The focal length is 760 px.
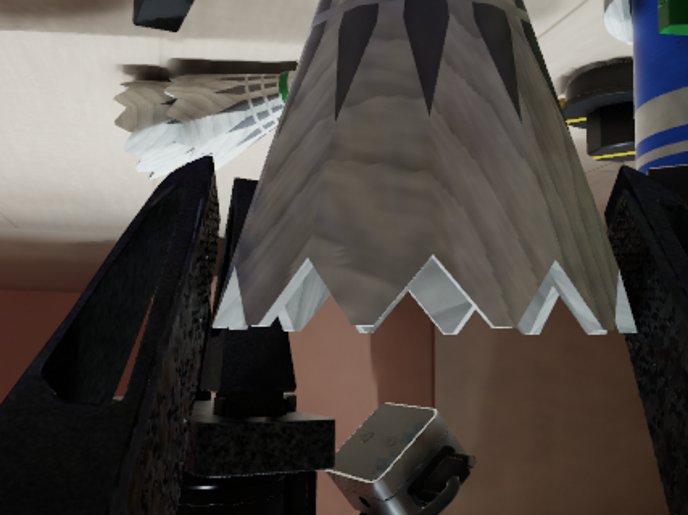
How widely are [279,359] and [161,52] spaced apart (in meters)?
0.257

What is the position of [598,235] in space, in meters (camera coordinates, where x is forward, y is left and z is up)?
(0.104, -0.035, 0.003)

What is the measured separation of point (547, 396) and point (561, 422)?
0.050m

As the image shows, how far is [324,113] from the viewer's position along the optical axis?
0.104 meters

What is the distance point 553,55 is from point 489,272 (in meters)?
0.376

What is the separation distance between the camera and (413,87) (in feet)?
0.329

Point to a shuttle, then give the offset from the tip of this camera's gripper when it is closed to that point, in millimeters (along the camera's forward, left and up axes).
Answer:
(490,182), offset (-32, -7, -2)

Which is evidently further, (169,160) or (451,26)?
(169,160)

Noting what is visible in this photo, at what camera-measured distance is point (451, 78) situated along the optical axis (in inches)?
3.98

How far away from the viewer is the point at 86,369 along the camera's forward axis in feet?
0.321

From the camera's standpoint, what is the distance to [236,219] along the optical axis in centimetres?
25.0

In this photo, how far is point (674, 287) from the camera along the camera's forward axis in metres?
0.101

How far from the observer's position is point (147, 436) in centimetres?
8.1

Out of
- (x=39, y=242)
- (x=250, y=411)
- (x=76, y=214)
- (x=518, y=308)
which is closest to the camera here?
(x=518, y=308)

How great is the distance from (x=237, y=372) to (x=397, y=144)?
154mm

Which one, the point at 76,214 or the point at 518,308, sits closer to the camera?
the point at 518,308

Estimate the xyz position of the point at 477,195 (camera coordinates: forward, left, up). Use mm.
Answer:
(95, -17, 8)

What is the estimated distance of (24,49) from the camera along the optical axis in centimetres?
43.4
